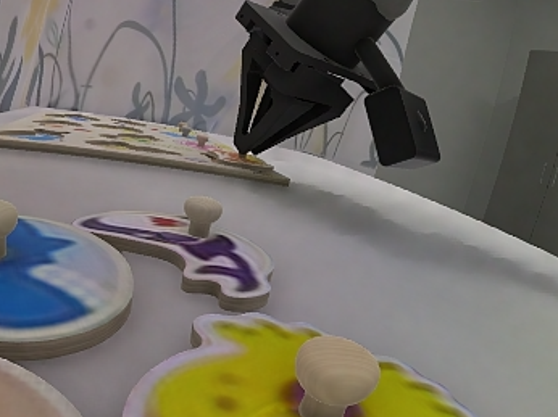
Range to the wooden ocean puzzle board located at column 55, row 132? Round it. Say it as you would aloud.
Twenty-eight centimetres
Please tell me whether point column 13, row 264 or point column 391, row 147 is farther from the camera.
Point column 391, row 147
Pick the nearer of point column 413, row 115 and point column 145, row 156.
Point column 413, row 115
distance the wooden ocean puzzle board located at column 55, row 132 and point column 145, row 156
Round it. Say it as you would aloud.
Eleven centimetres
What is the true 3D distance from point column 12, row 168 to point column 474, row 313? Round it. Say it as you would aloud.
Twenty-one centimetres
